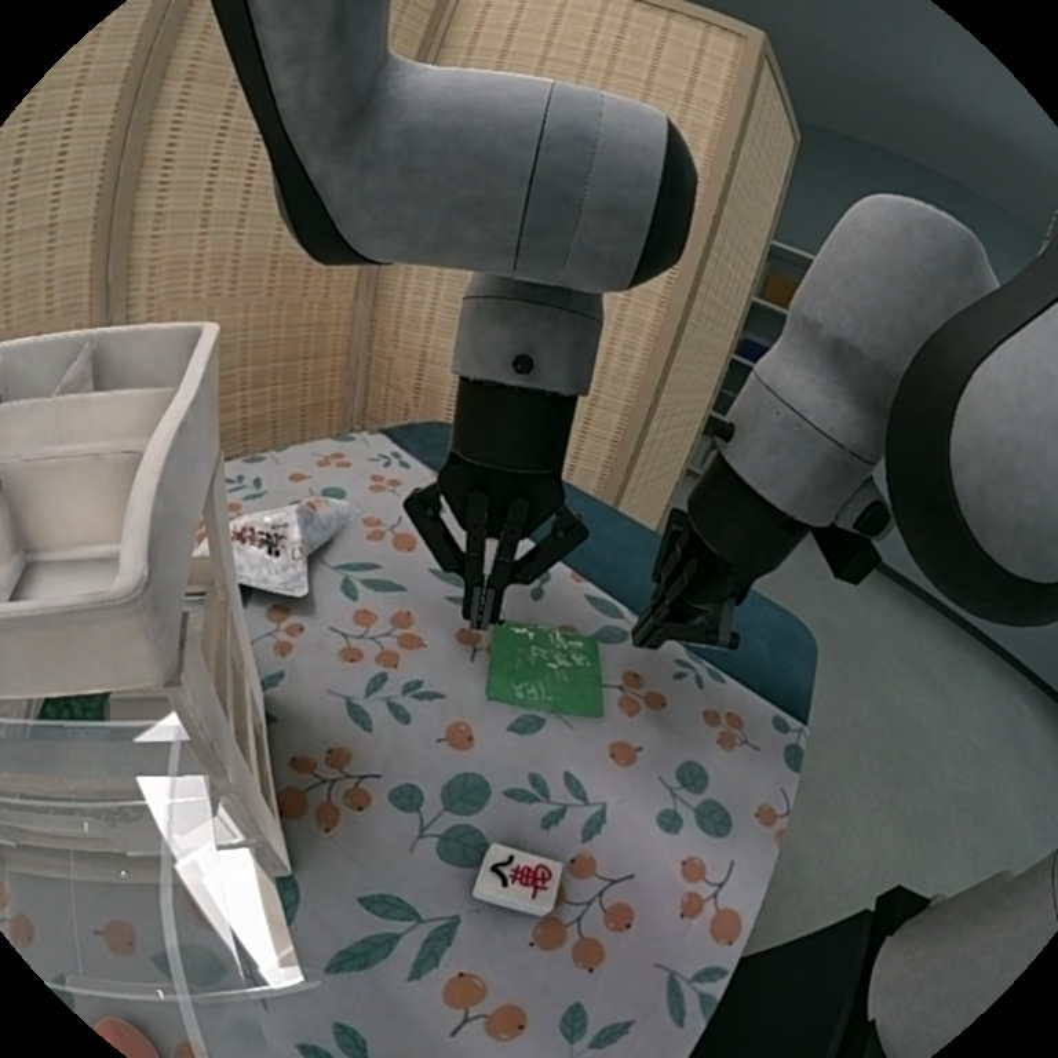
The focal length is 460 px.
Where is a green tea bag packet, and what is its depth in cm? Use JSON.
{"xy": [547, 668], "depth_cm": 36.3}
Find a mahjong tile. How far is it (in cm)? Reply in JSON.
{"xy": [528, 879], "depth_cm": 19.9}
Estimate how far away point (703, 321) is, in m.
0.856
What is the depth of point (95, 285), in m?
0.308
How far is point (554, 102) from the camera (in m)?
0.112
